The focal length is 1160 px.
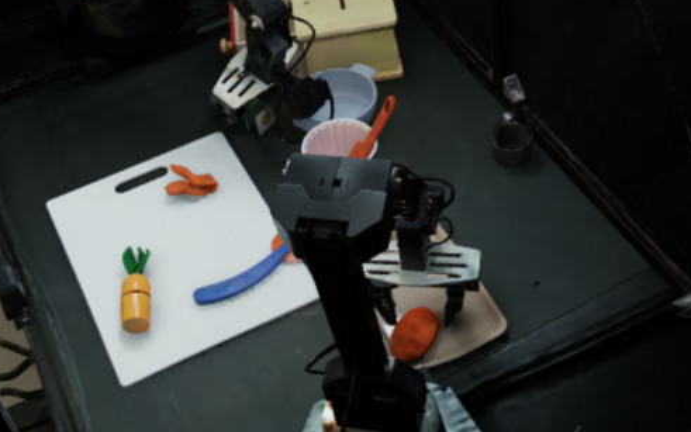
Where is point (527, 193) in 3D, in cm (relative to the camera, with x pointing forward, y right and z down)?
(157.0, 24.4, -3.1)

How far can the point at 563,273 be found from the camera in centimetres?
147.1

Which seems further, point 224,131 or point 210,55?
point 210,55

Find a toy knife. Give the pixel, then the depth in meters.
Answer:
(356, 152), 1.547 meters

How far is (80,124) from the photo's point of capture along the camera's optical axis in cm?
177.1

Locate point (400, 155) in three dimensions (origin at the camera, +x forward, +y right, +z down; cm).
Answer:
(164.6, 7.8, -8.6)

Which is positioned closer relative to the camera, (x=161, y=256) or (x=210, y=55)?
(x=161, y=256)

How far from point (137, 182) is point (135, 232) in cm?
10.5

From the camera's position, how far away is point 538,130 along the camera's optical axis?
1.622 m

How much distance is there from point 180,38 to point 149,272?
474 millimetres

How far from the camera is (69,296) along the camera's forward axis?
1539mm

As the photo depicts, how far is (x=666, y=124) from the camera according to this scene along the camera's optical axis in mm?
1336

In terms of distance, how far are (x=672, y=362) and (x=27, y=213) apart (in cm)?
90.1

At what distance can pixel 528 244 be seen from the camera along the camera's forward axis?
151.0 cm

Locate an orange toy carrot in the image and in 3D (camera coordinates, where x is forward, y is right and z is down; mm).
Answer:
[144, 287], at (1481, -257, 92)

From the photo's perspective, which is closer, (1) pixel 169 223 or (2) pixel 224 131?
(1) pixel 169 223

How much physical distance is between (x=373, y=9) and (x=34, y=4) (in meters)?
0.645

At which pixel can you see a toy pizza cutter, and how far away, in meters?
(279, 252), 1.526 meters

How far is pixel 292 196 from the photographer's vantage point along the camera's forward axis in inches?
37.33

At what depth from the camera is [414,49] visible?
1.799 m
